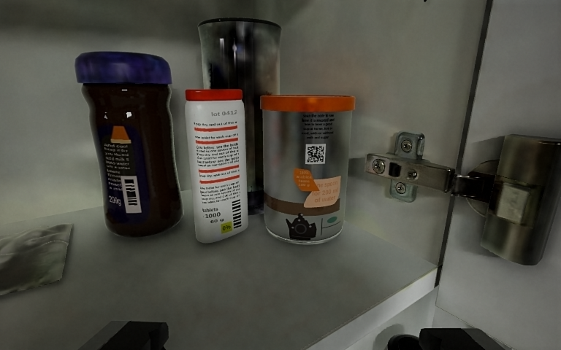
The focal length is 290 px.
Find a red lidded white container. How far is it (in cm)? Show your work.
Position in the image: (215, 152)
Endpoints: (213, 89), (220, 240)
Size in pixels = sqrt((220 - 213)**2 + (240 - 89)**2) = 151 px
True size ~ 11.9 cm
Distance from the camera = focal length * true size / size in pixels = 290 * 11.9 / 151 = 22.9 cm
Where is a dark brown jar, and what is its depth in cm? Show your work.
Position in the image: (133, 207)
Endpoints: (125, 83), (141, 236)
Size in pixels = sqrt((141 - 125)**2 + (236 - 83)**2) = 154 px
True size ~ 12.2 cm
Distance from the camera = focal length * true size / size in pixels = 290 * 12.2 / 154 = 23.0 cm
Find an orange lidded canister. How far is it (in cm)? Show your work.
Position in the image: (304, 158)
Endpoints: (306, 244), (307, 112)
Size in pixels = sqrt((307 - 306)**2 + (244 - 112)**2) = 132 px
True size ~ 10.4 cm
Distance from the camera = focal length * true size / size in pixels = 290 * 10.4 / 132 = 22.8 cm
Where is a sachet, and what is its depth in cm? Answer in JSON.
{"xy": [32, 256], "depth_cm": 20.6}
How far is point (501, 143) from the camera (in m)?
0.162
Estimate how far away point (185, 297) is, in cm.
17.4
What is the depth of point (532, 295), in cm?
16.3
